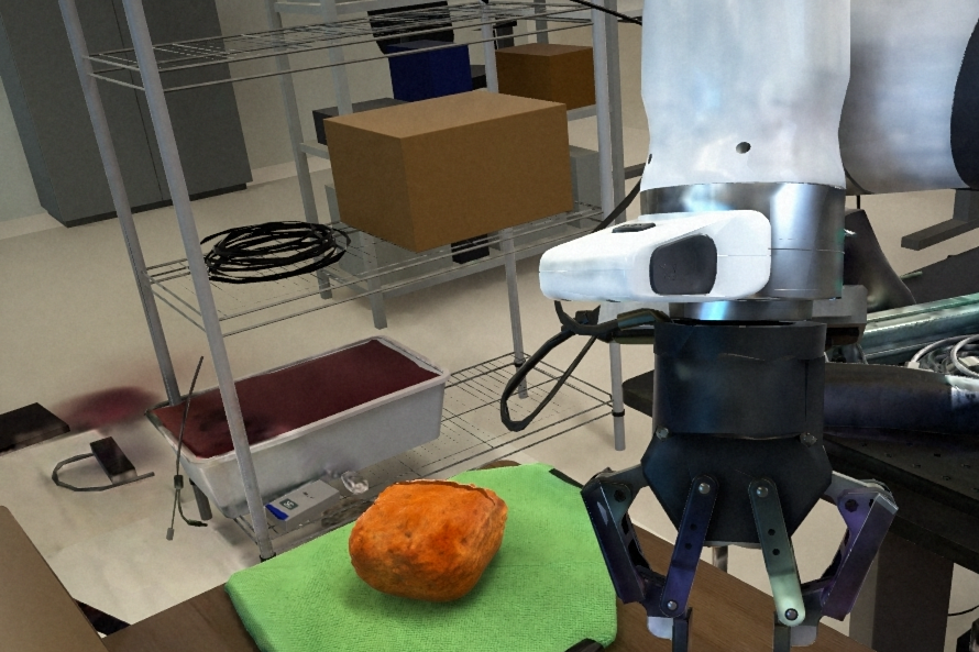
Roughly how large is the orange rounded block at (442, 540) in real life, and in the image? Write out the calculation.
Actual size: about 10.7 cm
Edge pixels: (353, 526), (498, 550)
Size in pixels = sqrt((498 - 353)^2 + (550 - 526)^2) = 147 px
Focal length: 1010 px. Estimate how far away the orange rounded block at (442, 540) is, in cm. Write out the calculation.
Distance from the camera = focal length * actual size / size in pixels = 1010 * 10.7 / 147 = 73.5 cm
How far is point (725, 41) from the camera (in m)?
0.393
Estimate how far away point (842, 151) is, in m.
0.462
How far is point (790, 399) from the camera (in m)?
0.420
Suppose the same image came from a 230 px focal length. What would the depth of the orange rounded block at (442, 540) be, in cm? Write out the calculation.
Distance from the camera = focal length * actual size / size in pixels = 230 * 10.7 / 147 = 16.7 cm
